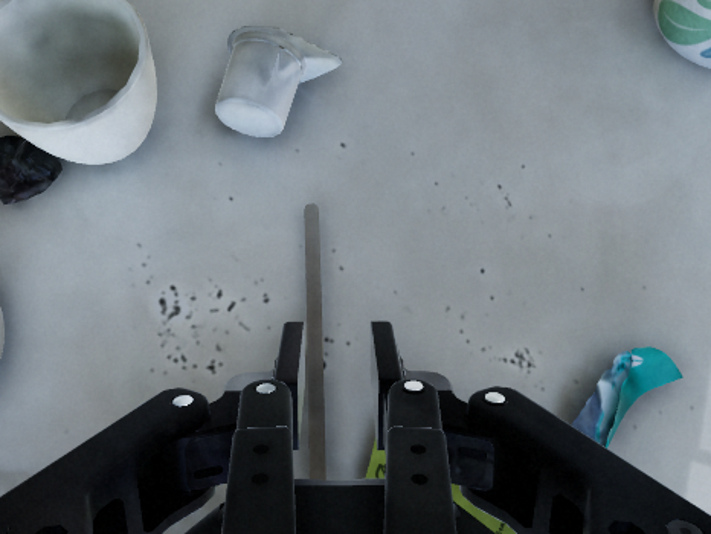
Which is closer to the camera if you compare the small white cup at x=52, y=51 and pixel x=186, y=504?
Answer:
pixel x=186, y=504
Tell me how far into the scene the small white creamer pod at x=264, y=113 sits, measured from the camera. (Unit: m) Leave out the unit.
Answer:
0.250
Work out how far the wooden coffee stirrer at x=316, y=373 is from the camera's viewpoint. (Unit: m) Leave out the unit.
Answer:
0.235
What depth does the camera see pixel x=585, y=444 at (m)? Leave out the unit.
Answer:
0.129
